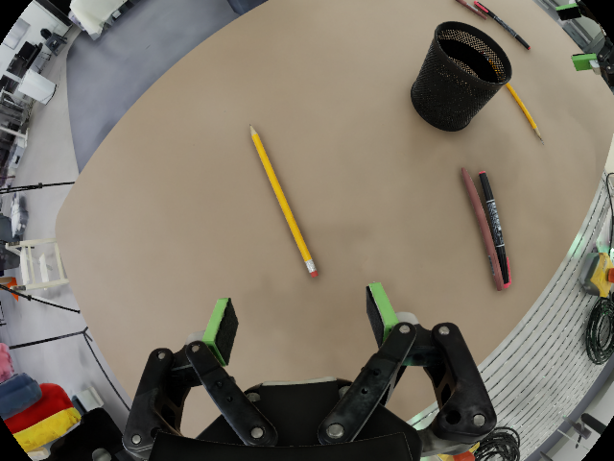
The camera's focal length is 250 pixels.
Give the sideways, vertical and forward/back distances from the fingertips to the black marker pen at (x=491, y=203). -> right by 209 mm; up by 43 mm; forward by 72 mm
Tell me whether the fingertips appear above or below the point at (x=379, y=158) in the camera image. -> below
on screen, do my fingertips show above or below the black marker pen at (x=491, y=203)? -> below
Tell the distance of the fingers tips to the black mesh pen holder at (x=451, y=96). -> 219 mm
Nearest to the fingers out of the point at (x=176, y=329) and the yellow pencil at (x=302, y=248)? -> the yellow pencil at (x=302, y=248)
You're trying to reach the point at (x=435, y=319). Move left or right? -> right
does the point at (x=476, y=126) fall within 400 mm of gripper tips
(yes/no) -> yes
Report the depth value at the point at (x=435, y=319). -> 225 mm
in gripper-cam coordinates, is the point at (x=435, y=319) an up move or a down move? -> down
